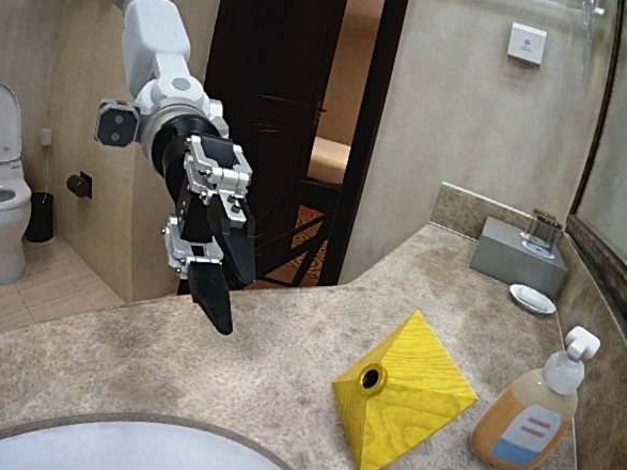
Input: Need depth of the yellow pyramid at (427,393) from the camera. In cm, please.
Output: About 23.6 cm.
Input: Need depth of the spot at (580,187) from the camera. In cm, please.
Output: About 68.1 cm.
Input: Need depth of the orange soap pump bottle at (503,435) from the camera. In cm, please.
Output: About 24.9 cm.
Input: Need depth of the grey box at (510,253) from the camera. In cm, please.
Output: About 68.6 cm.
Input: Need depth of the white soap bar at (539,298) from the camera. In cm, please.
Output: About 60.6 cm.
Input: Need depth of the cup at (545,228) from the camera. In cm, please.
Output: About 65.9 cm.
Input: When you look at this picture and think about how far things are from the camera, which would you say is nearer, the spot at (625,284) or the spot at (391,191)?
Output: The spot at (625,284).
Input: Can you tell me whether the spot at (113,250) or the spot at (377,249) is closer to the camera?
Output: The spot at (377,249).
